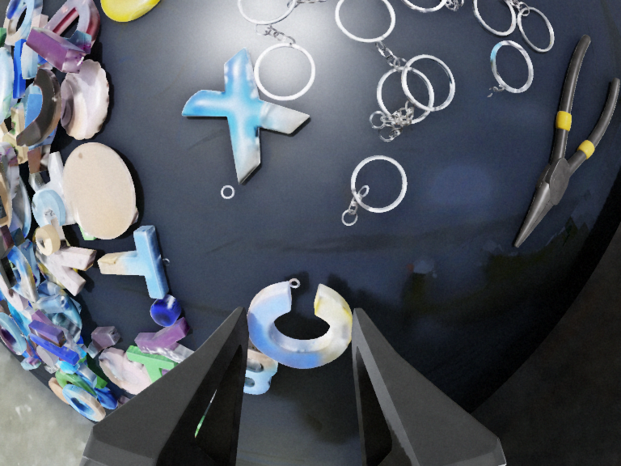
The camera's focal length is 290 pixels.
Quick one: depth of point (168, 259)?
0.156 metres
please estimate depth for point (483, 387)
0.194 metres
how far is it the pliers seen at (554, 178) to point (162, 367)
0.282 metres
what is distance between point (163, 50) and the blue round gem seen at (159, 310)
0.144 metres
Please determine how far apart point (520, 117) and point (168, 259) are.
0.214 metres
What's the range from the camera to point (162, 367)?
0.178 metres
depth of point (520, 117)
0.122 metres
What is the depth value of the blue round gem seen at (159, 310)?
0.153 metres
